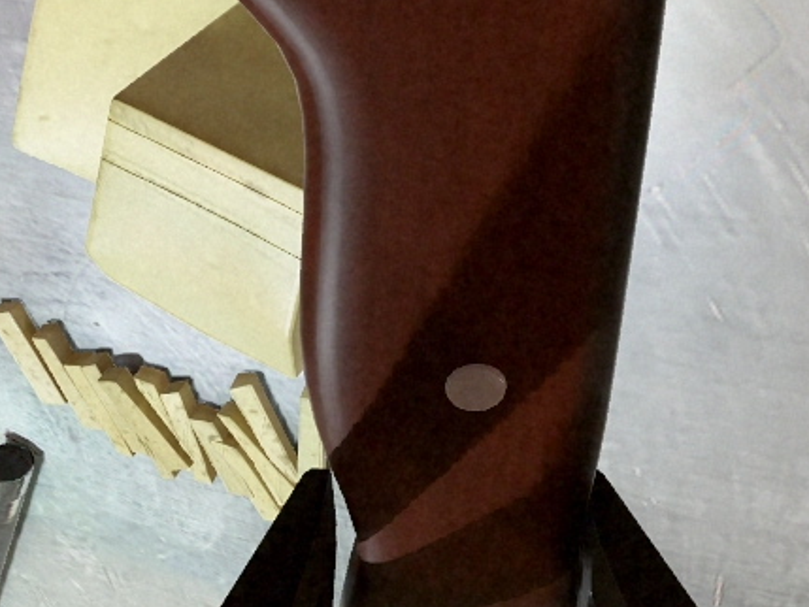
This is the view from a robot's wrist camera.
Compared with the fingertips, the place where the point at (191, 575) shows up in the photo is lower.
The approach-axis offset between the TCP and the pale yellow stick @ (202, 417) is 217 mm.
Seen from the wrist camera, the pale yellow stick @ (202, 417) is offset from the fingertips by 114 mm to the left.
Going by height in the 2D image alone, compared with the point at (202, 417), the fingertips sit lower.
